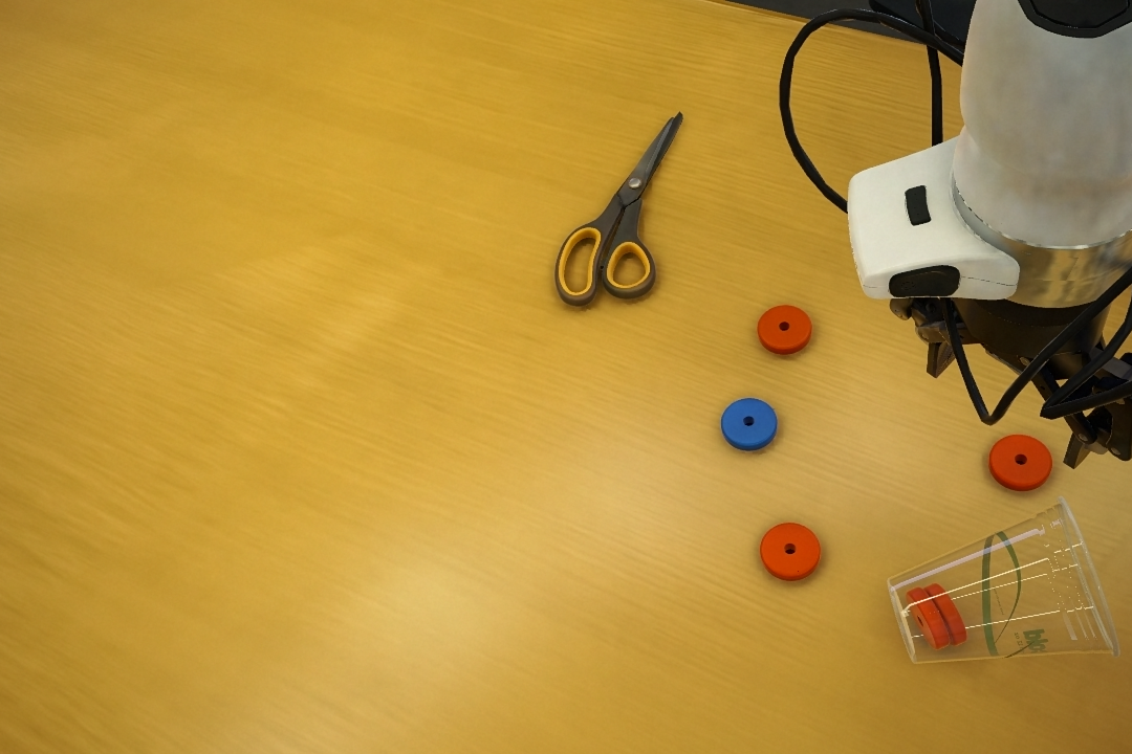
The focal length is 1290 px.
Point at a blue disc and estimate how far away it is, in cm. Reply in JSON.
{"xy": [763, 431], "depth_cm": 87.3}
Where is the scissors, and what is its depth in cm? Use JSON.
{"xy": [634, 184], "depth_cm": 100.8}
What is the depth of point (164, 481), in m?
0.96
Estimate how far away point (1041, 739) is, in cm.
74.4
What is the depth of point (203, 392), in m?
1.00
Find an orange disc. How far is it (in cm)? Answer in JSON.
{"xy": [1018, 480], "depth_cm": 81.9}
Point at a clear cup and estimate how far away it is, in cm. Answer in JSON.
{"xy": [1037, 583], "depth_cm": 71.3}
